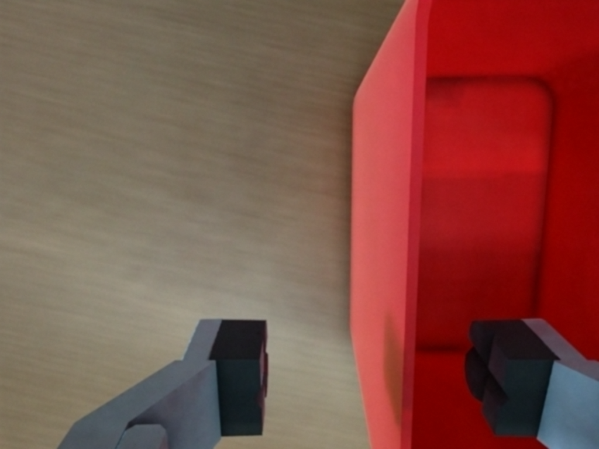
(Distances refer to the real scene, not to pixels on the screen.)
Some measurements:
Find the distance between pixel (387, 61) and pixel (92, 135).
0.145m.
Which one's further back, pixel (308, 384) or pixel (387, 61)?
Pixel (308, 384).
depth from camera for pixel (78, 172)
0.189m.
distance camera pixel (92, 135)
0.186m.
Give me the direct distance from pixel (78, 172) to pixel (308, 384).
0.145m.
